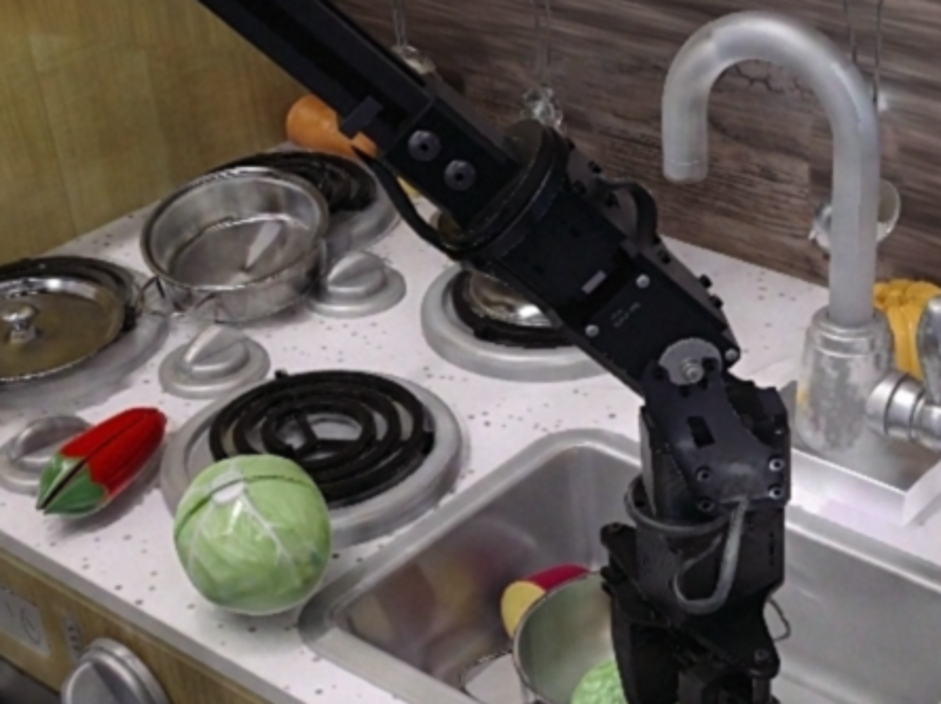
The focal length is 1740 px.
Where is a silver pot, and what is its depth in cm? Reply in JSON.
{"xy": [259, 218], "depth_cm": 94.8}
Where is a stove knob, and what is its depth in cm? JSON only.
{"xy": [356, 267], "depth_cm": 90.5}
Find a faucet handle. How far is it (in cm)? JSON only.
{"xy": [935, 400], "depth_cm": 71.4}
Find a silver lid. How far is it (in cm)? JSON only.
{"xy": [1, 326], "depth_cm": 84.6}
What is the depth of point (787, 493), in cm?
58.0
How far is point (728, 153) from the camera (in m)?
0.906
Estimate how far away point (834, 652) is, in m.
0.739
